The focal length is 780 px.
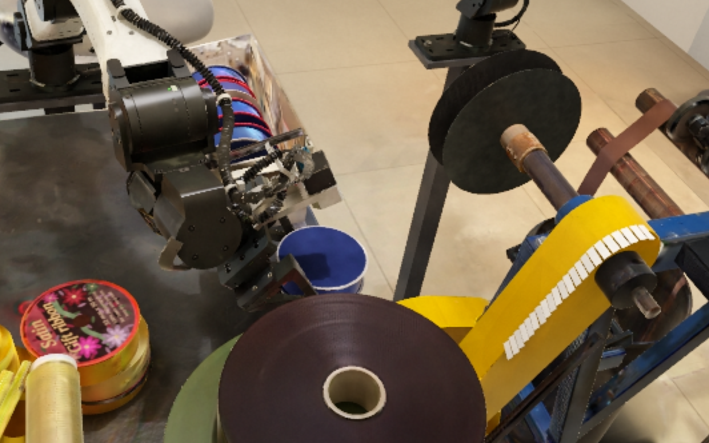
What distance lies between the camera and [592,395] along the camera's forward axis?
1360 mm

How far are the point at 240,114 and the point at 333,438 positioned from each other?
0.492 meters

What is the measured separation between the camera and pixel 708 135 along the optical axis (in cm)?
109.0

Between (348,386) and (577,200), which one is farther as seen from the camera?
(577,200)

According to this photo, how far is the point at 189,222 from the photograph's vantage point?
61.8 centimetres

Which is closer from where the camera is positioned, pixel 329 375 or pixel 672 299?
pixel 329 375

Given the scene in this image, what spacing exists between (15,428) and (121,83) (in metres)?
0.297

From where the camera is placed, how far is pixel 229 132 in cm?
66.1

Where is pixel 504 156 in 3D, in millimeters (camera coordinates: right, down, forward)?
(218, -94, 1126)

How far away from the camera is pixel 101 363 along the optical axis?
26.14 inches

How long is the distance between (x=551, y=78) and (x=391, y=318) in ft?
1.911

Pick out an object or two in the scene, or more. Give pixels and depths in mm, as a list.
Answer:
- yellow spool [84, 326]: 682 mm
- black disc [488, 160]: 1120 mm

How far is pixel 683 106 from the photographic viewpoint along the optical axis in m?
1.109

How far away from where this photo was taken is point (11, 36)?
1548mm

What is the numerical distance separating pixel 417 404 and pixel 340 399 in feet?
0.214

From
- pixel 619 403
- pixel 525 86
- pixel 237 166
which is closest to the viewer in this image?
pixel 237 166

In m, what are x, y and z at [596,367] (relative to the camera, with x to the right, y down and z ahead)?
(0.378, 0.228, 1.217)

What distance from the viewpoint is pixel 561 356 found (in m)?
1.539
